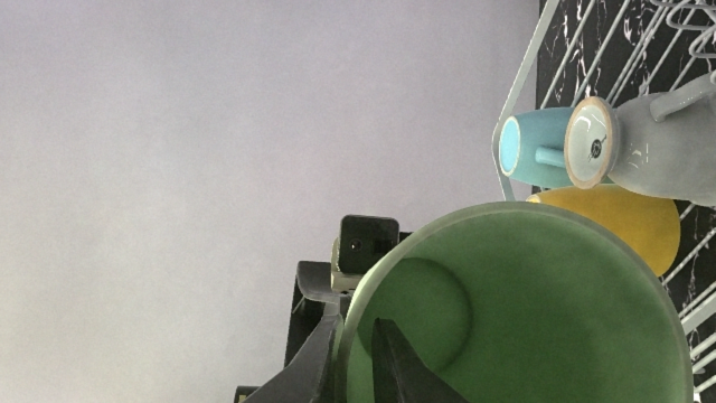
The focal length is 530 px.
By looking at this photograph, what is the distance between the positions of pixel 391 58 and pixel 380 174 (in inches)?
6.91

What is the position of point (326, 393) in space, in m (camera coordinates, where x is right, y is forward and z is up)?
(-0.006, 0.101, -0.037)

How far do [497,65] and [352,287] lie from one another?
22.75 inches

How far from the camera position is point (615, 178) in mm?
380

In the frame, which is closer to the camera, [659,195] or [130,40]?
[659,195]

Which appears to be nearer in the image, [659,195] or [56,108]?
[659,195]

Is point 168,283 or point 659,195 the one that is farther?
point 168,283

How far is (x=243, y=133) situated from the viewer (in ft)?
2.556

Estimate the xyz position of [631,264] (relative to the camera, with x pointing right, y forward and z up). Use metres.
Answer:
(0.068, 0.131, -0.016)

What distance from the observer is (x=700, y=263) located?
427mm

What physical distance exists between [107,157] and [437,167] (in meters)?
0.483

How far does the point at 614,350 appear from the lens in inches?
6.02

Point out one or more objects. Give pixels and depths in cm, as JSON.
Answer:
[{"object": "white wire dish rack", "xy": [704, 7], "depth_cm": 37.3}]

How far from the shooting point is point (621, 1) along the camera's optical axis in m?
0.558

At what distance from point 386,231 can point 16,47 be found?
67.4 cm

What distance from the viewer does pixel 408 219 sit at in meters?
0.801

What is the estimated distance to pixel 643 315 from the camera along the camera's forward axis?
13.8 centimetres

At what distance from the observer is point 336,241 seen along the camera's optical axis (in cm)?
39.0
